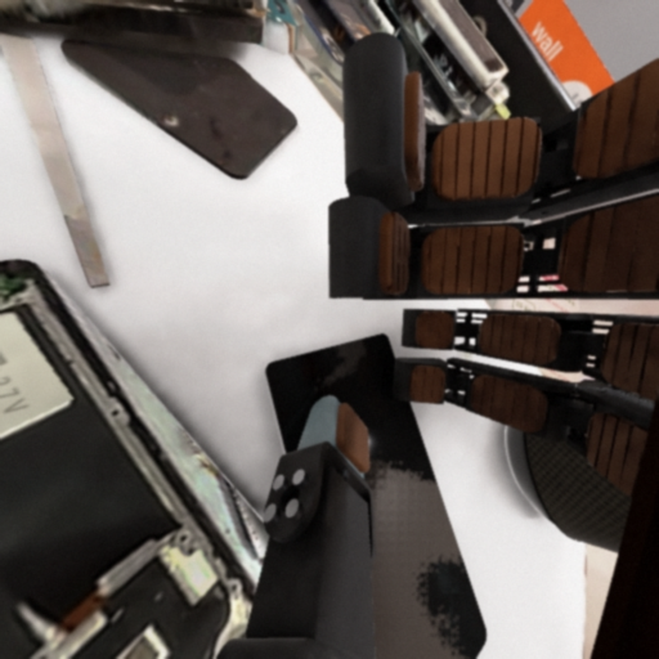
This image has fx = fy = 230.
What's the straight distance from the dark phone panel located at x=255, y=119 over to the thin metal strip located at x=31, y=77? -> 8.9 cm or so.
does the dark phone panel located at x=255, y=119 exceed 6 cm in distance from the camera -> Yes.
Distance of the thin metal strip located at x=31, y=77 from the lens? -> The camera is 8.8 cm from the thin metal strip located at x=31, y=77.
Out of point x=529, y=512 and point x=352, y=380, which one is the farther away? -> Point x=529, y=512 is further.
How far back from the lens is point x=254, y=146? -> 12.7 cm or so.
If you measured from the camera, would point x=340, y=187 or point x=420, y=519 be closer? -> The closer one is point x=420, y=519.
